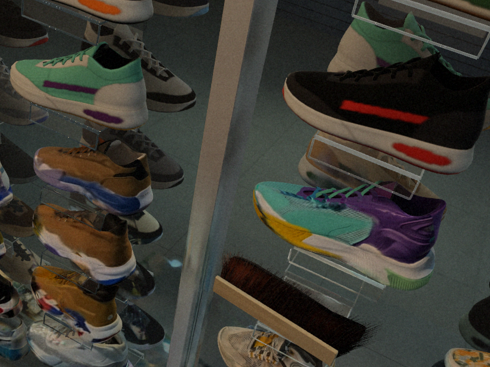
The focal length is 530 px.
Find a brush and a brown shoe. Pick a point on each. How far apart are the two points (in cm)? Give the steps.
Brush: at (279, 300), depth ≈ 79.8 cm
Brown shoe: at (122, 173), depth ≈ 85.7 cm
Offset across the image ≈ 31.9 cm
Depth offset = 85.7 - 79.8 = 5.9 cm
Total distance = sqrt(offset across the image^2 + depth offset^2) = sqrt(31.9^2 + 5.9^2) = 32.4 cm
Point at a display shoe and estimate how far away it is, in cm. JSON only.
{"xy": [97, 92], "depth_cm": 77.8}
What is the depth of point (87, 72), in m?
0.77
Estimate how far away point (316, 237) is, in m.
0.67
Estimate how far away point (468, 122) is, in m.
0.55
